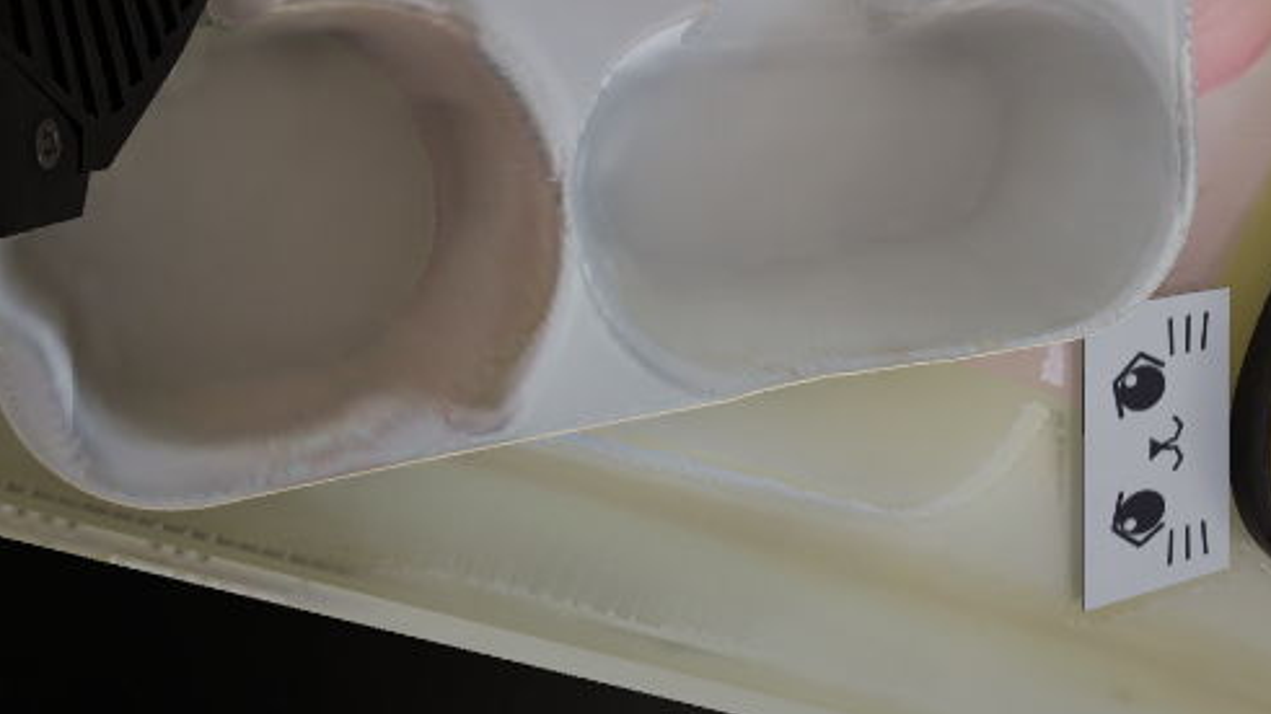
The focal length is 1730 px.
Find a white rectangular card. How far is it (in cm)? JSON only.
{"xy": [1137, 363], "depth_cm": 40.1}
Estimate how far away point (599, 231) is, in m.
0.338
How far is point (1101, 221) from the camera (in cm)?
35.5
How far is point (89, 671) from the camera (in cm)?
68.4
